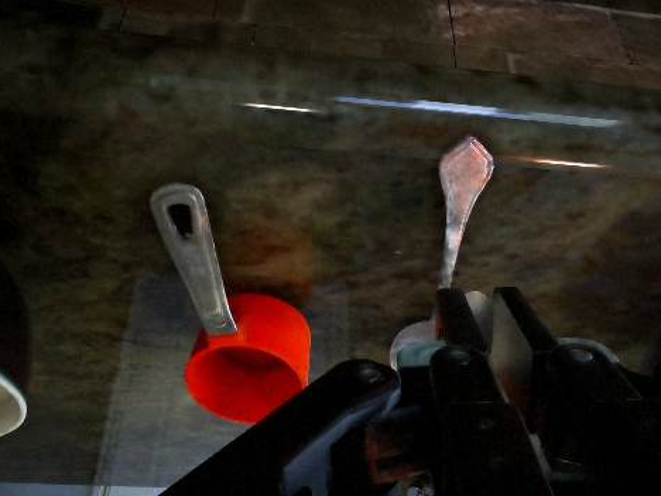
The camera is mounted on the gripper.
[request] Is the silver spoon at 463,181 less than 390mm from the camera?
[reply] yes
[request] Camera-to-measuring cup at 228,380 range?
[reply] approx. 291mm
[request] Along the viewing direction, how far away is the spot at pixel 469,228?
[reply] approx. 237mm
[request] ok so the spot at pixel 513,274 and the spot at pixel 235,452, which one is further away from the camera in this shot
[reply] the spot at pixel 513,274
